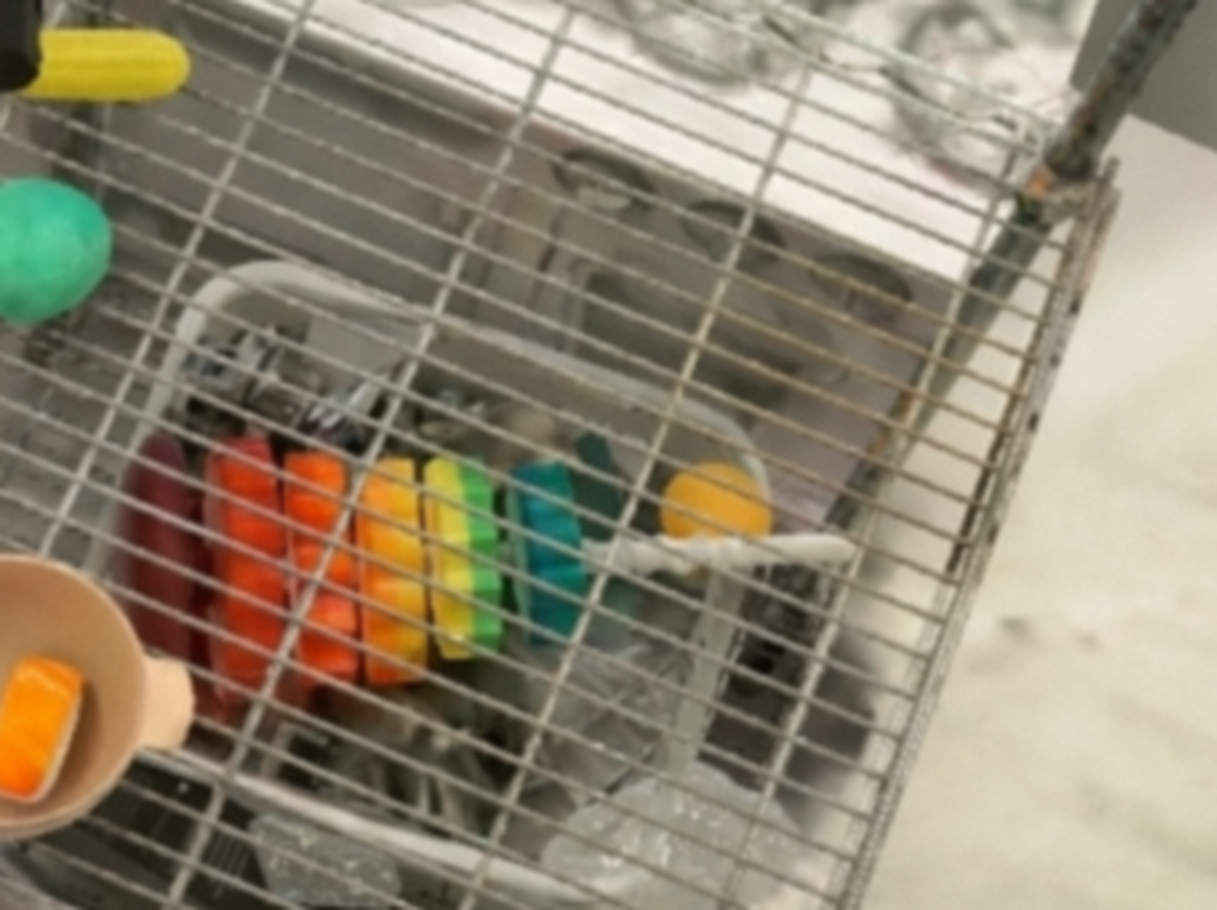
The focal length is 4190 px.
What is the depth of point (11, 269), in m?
1.84
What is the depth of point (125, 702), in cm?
179.1
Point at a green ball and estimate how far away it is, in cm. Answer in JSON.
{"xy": [14, 233], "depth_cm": 184.5}
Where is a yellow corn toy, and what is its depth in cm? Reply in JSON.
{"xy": [99, 53], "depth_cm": 192.6}
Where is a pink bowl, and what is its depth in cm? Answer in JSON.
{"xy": [1, 605], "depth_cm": 180.9}
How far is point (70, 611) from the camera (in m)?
1.80
